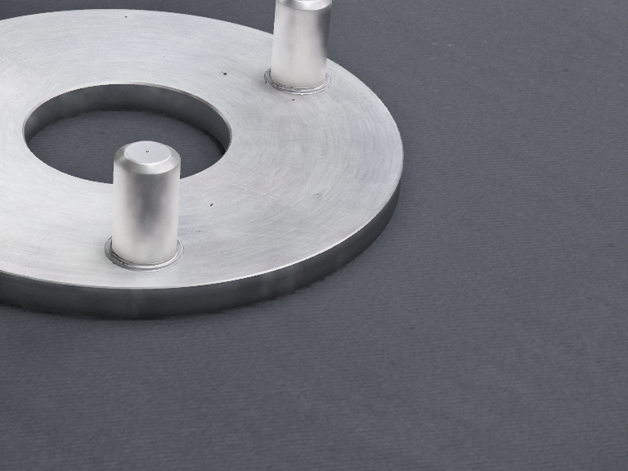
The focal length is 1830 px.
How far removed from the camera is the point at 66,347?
389 mm

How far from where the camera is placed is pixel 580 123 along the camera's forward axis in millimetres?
491

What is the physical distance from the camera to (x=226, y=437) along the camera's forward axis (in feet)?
1.21

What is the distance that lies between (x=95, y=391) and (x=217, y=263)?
0.04 metres

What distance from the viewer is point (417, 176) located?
0.46m

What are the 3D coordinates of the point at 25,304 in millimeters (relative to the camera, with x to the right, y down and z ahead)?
(-63, 15, 399)

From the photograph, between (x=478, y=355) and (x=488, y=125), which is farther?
(x=488, y=125)

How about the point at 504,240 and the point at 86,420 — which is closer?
the point at 86,420

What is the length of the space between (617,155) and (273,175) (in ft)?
0.32

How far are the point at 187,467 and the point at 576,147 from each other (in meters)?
0.17

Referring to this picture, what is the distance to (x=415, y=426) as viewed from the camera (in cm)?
37.5

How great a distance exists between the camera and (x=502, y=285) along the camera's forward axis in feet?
1.38

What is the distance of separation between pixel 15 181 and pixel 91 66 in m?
0.06

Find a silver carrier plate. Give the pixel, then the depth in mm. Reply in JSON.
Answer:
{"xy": [311, 172], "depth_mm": 442}

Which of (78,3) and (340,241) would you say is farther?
(78,3)

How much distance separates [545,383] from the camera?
391 millimetres

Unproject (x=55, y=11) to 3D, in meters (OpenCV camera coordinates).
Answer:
(-0.074, -0.064, 0.523)

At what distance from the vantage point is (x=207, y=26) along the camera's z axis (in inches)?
19.85
